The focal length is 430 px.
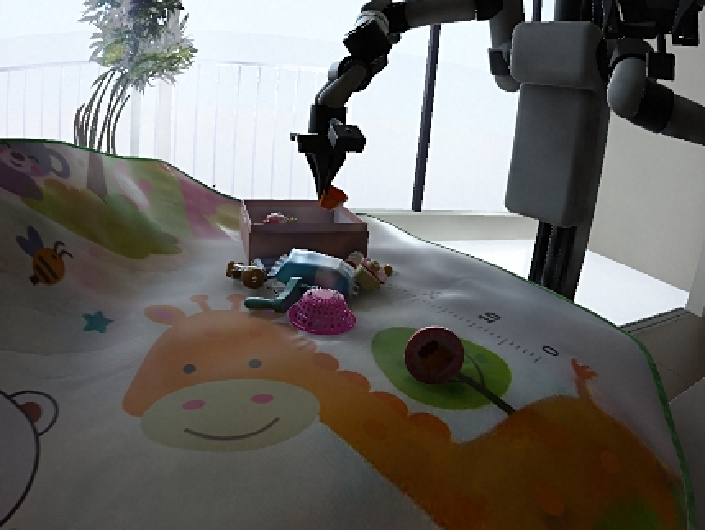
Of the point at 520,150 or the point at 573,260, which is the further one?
the point at 573,260

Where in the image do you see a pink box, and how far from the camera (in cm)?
(333,220), 89.9 cm

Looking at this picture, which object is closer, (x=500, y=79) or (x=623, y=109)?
(x=623, y=109)

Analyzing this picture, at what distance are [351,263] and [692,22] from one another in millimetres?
605

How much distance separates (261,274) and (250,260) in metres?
0.099

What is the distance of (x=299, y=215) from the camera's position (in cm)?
87.2

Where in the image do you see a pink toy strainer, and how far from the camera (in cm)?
(309, 297), 49.6 cm

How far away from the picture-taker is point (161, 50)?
1.876 metres

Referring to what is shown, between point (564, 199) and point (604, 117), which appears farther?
point (604, 117)

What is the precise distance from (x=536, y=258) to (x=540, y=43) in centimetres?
48.9

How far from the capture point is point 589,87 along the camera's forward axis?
2.208 ft

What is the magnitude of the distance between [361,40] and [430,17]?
327mm

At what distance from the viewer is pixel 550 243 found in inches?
35.99

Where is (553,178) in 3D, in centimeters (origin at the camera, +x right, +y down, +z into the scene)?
(39.3, -17.1, 76.9)

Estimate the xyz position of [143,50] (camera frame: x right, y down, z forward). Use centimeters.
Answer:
(-109.9, -109.9, 185.9)

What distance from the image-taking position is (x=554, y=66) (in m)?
0.690

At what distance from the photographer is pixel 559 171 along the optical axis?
0.755 meters

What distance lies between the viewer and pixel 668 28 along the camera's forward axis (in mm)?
408

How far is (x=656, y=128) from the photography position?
57.2cm
